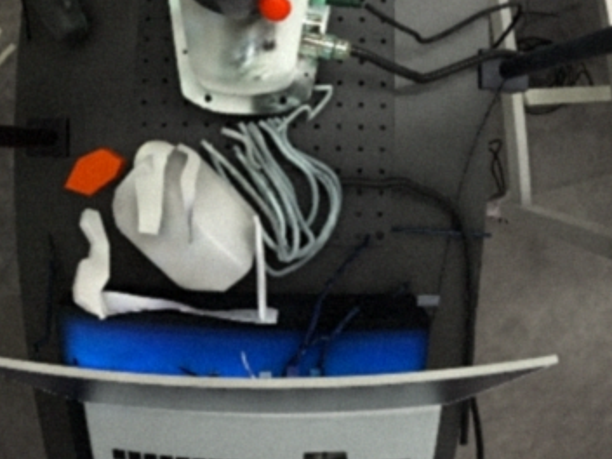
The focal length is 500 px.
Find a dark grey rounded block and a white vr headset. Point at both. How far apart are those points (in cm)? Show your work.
Dark grey rounded block: at (61, 2), depth ~ 51.3 cm
White vr headset: at (166, 195), depth ~ 47.5 cm
Offset in the image plane ~ 26.0 cm
Depth offset = 51.3 - 47.5 = 3.8 cm
Total distance = sqrt(offset in the image plane**2 + depth offset**2) = sqrt(26.0**2 + 3.8**2) = 26.3 cm
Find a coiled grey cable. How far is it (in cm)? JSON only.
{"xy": [270, 202], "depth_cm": 56.6}
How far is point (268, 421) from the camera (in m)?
0.480
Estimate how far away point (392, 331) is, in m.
0.507
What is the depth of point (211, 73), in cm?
46.6
